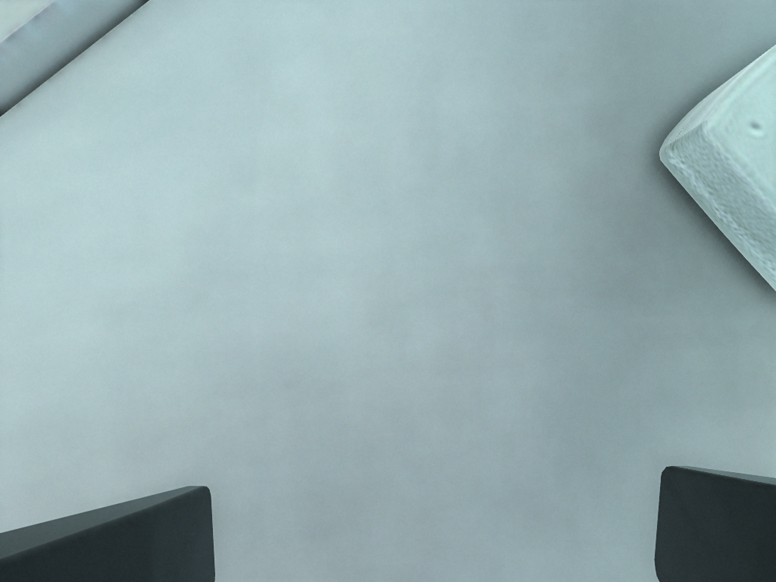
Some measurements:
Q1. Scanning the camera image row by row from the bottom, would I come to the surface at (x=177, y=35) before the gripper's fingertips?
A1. No.

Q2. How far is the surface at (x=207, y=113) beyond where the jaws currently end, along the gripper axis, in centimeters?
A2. 6.3 cm or so.

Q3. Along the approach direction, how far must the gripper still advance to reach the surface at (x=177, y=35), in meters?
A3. The surface at (x=177, y=35): 0.068 m.

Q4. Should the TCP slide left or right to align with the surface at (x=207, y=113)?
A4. The surface at (x=207, y=113)? left.

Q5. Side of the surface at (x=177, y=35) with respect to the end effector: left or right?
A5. Left!

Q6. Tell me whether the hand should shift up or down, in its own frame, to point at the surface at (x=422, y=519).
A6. Move down.

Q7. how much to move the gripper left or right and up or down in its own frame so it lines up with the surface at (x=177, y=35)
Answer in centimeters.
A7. Move 5.3 cm left and 7.9 cm up.

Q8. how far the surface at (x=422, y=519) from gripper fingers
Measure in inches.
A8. 2.0 in in a straight line.

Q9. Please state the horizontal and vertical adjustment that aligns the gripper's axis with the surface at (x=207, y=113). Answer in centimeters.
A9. Go 4.6 cm left and 6.1 cm up.

